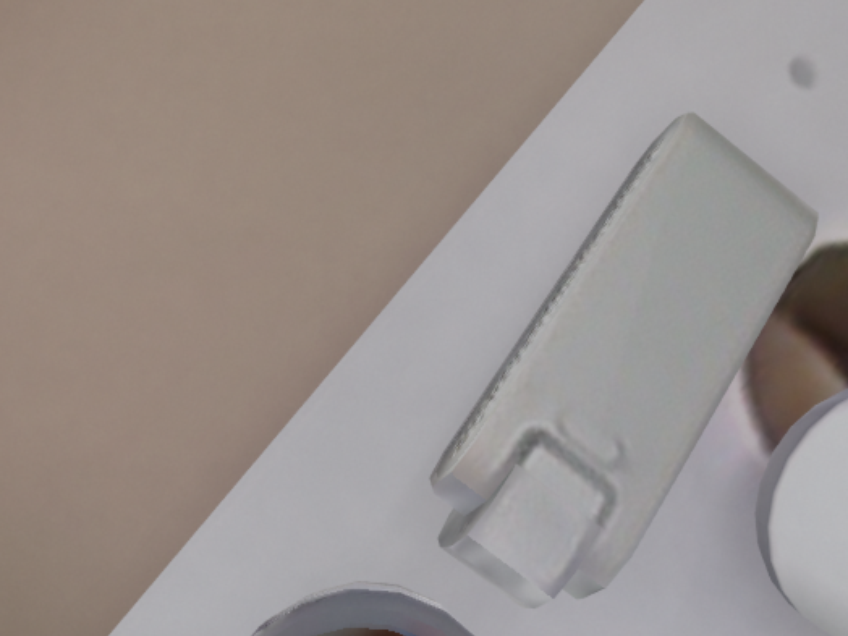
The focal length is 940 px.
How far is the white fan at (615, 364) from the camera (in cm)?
18.3
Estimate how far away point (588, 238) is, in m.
0.205
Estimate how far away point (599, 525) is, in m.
0.174
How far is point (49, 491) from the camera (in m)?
0.263
